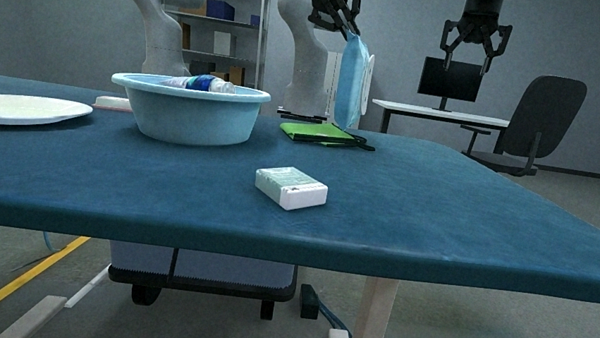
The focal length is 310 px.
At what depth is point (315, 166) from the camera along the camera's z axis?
49.1 centimetres

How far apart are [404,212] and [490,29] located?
21.42 inches

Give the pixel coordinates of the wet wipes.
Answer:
(350, 93)

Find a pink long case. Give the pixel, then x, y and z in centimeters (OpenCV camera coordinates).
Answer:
(114,101), at (-40.0, -14.4, 69.2)

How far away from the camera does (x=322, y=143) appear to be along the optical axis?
2.088ft

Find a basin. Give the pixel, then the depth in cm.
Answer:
(162, 104), 46.8 cm

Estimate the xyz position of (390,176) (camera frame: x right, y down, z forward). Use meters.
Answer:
(0.150, 0.013, 0.492)

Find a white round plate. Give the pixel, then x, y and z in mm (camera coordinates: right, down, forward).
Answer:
(40, 114), at (-435, -90, 543)

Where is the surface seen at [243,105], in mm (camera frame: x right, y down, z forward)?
(-91, -104, 511)

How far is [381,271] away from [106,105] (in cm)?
68.5

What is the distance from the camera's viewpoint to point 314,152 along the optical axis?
22.63 inches

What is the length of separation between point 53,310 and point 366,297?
1.050 metres

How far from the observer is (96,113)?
0.640 meters

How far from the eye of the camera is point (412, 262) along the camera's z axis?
26.5 cm

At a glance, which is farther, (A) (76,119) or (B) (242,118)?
(A) (76,119)

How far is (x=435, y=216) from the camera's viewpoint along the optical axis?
35.7cm

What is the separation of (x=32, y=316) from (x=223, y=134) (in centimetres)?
102.8

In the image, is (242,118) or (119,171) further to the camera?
(242,118)

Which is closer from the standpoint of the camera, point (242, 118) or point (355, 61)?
point (242, 118)

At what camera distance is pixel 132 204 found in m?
0.291

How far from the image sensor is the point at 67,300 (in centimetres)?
110.7
